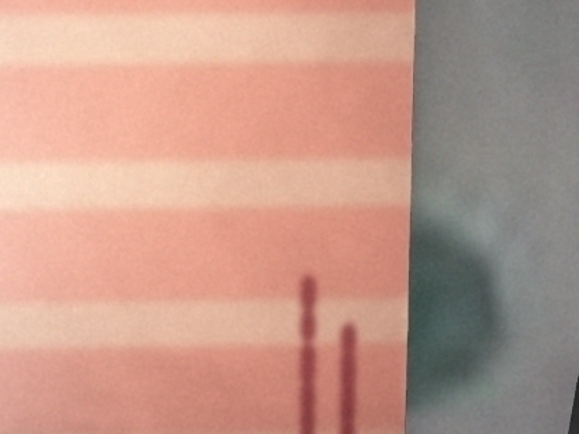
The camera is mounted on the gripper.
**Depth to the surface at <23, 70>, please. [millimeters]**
94mm

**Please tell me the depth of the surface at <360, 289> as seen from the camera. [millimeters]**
102mm

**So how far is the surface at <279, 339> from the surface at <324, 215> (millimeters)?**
14mm

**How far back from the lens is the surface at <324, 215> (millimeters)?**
100mm

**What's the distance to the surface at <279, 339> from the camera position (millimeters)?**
102mm

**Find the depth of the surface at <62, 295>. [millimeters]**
99mm

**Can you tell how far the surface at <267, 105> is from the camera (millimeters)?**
97mm

